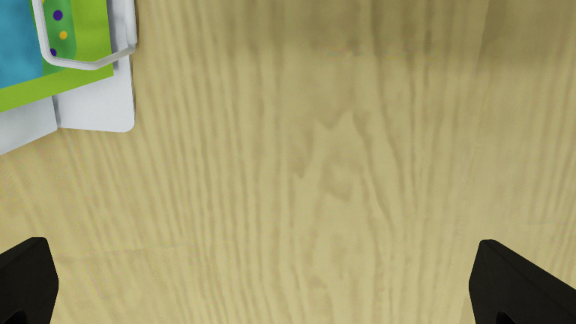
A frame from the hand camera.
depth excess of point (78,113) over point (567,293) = 16.6 centimetres.
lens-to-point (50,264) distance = 11.3 centimetres.
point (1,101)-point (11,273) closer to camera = Point (11,273).
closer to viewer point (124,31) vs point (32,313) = Point (32,313).
